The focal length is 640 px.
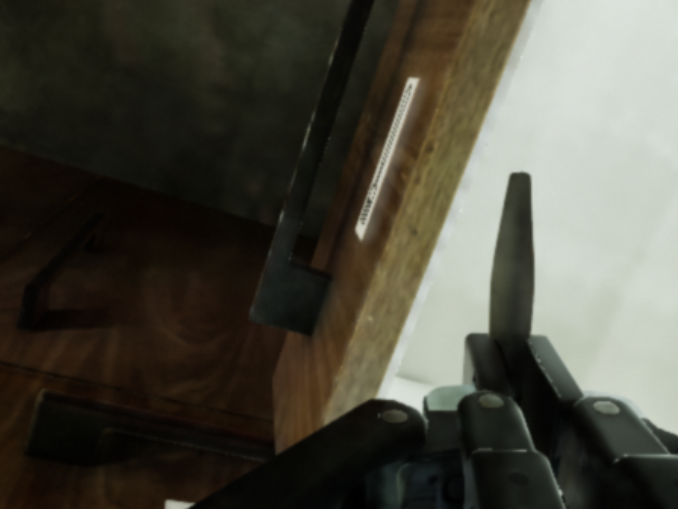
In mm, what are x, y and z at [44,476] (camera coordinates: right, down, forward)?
(-147, 111, 324)

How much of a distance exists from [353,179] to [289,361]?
0.375 feet

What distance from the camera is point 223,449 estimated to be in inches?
13.71

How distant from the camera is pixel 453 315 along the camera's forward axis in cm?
37.6

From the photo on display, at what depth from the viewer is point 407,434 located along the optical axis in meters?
0.110

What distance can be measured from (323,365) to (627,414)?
191 mm

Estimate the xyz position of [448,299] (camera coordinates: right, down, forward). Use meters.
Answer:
(0.064, 0.026, 0.373)

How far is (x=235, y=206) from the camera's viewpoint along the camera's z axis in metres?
1.068

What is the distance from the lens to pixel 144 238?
721 mm

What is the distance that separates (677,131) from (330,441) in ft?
1.097

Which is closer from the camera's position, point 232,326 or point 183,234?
point 232,326

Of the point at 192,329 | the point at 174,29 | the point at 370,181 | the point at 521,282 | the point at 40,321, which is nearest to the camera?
the point at 521,282

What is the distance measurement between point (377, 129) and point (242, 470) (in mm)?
213

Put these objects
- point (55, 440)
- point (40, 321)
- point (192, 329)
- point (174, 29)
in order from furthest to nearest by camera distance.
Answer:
point (174, 29) > point (192, 329) > point (40, 321) > point (55, 440)

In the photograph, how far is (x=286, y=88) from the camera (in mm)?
1024

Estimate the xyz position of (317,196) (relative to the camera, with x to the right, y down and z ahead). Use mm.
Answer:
(-36, -97, 1079)

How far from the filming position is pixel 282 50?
100.7 centimetres

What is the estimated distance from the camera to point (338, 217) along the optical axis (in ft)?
1.186

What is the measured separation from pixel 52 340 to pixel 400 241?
0.309 metres

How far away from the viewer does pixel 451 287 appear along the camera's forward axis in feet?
1.216

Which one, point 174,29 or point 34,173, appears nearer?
point 34,173

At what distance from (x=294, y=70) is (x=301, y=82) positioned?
0.021 meters

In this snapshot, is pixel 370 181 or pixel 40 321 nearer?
pixel 370 181
